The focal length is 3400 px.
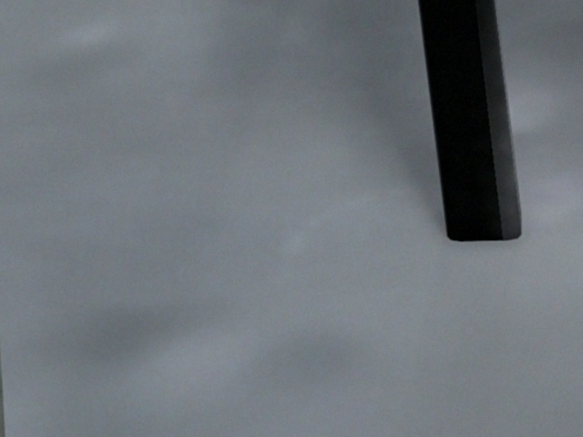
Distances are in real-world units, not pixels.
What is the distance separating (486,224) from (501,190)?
12 millimetres

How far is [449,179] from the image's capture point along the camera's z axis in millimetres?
1000

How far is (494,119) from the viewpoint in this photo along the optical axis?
3.252 feet

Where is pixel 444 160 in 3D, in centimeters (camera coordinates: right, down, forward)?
(4.5, -1.7, 99.8)

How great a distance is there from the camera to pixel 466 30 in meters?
0.981

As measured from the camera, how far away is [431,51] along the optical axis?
0.985 m

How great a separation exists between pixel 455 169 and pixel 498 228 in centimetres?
2.3

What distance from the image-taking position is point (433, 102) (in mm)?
992

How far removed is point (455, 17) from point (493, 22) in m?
0.011

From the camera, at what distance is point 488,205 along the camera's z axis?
39.45 inches

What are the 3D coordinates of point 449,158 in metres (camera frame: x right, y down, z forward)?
(0.046, -0.018, 0.997)

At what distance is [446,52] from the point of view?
3.229 feet

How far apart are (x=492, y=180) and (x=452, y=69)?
0.037m

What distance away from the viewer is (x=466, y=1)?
978mm

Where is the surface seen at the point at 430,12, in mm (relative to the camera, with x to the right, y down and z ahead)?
(40, -59, 980)

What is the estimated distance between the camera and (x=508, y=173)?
3.276ft
